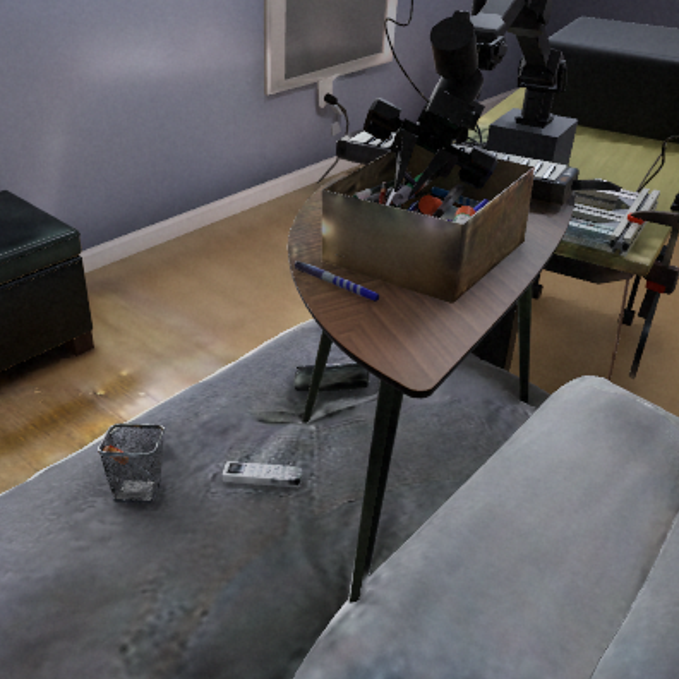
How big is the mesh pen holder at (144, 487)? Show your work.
True size: about 13.8 cm
Edges: (127, 502), (132, 423)
Size in pixels = sqrt((132 - 127)^2 + (502 - 423)^2) = 79 px
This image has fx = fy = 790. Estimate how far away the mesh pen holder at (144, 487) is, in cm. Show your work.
Distance = focal length * true size / size in pixels = 790 * 13.8 / 79 = 138.0 cm
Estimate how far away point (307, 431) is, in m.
1.551
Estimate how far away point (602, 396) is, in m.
1.361
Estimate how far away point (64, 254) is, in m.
2.337
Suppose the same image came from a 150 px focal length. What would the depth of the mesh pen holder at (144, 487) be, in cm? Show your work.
Distance = focal length * true size / size in pixels = 150 * 13.8 / 79 = 26.2 cm
